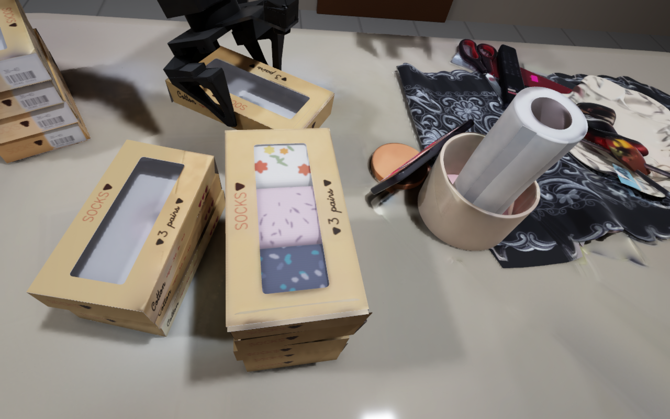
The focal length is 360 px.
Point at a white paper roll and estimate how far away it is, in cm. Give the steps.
Position in the image: (498, 164)
Edges: (494, 124), (542, 174)
Span in the image = √((542 − 494)² + (174 − 124)²) = 69 px
Physical span ≈ 7.3 cm
Depth = focal length × physical span / span in the image = 360 × 7.3 / 69 = 38.1 cm
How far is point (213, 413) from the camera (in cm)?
35.4
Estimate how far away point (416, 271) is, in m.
0.47
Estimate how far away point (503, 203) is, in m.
0.43
